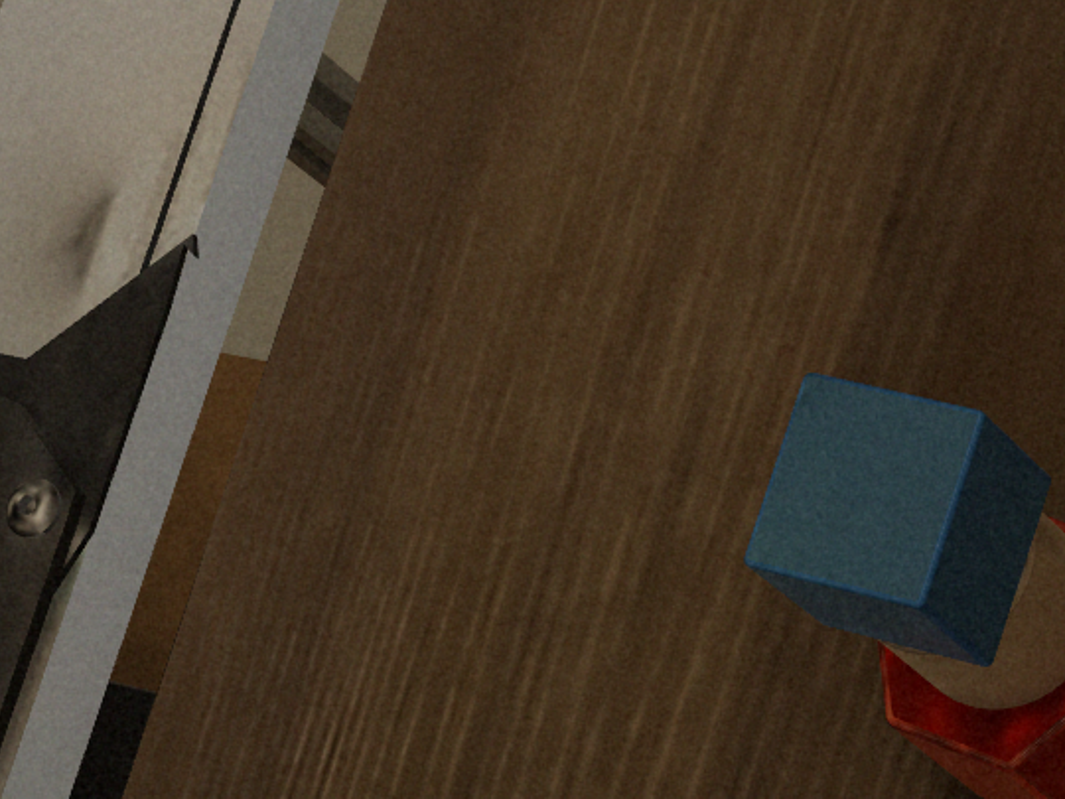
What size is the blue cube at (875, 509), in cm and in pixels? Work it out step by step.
Actual size: about 3.9 cm
Edge pixels: (771, 475), (1027, 558)
Size in the image = sqrt((1027 - 771)^2 + (558 - 475)^2) = 269 px
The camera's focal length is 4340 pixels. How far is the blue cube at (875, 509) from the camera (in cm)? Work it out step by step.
Depth = focal length * actual size / size in the image = 4340 * 3.9 / 269 = 62.9 cm
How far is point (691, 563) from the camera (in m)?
0.707
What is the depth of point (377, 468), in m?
0.740
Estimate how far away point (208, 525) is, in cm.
141.8
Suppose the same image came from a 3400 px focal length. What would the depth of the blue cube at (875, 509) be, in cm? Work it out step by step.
Depth = focal length * actual size / size in the image = 3400 * 3.9 / 269 = 49.3 cm
